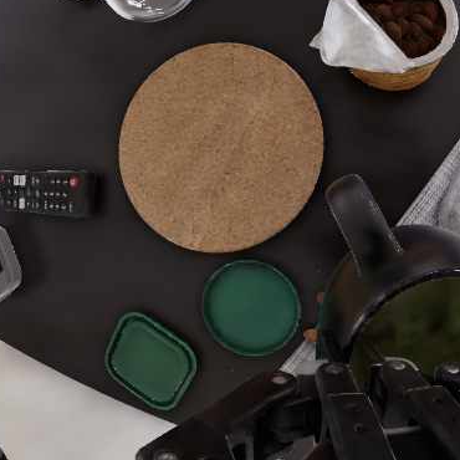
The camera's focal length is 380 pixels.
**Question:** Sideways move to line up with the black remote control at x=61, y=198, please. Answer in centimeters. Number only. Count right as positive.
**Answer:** -22.7

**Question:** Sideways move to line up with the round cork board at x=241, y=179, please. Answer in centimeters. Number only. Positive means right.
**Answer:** -4.8

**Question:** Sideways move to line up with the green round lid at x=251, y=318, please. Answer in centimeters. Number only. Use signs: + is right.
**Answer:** -4.1

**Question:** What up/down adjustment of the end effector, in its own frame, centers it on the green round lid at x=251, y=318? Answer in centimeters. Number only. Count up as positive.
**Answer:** -4.4

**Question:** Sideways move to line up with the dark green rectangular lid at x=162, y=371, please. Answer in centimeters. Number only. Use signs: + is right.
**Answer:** -13.2

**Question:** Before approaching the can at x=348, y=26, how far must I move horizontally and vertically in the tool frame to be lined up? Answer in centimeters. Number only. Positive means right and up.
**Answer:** +2.3, +17.9

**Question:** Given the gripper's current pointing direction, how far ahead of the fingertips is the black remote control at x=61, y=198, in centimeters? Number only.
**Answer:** 18.6

